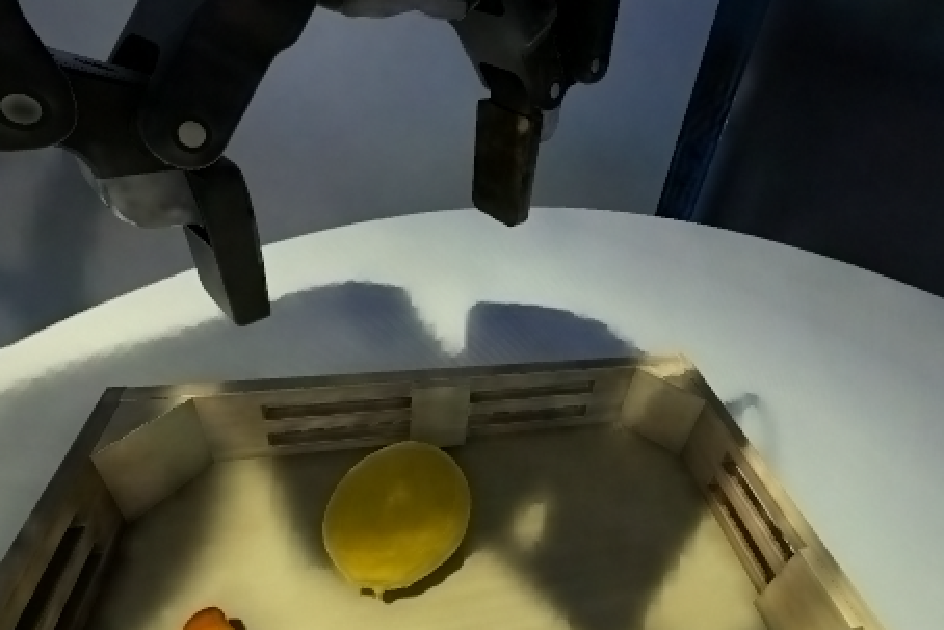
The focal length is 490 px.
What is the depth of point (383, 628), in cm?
20.0
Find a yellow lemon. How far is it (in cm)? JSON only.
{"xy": [379, 552], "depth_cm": 18.7}
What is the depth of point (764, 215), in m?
1.067
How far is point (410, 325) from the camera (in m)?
0.368
